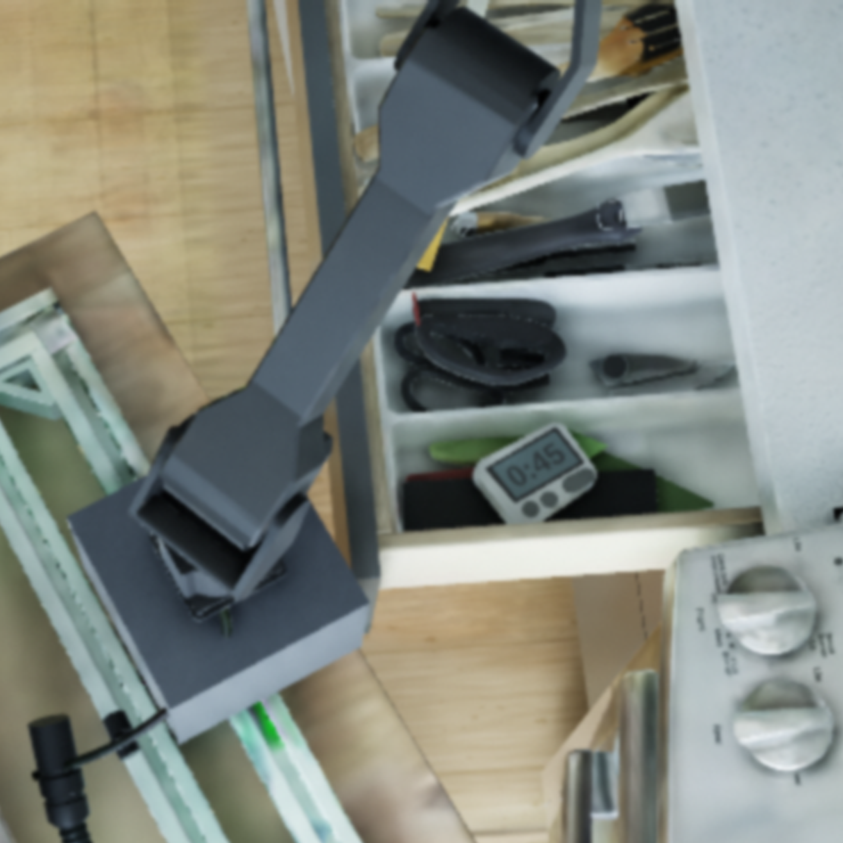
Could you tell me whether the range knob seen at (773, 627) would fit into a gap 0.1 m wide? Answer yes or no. Yes
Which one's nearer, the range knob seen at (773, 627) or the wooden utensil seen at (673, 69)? range knob
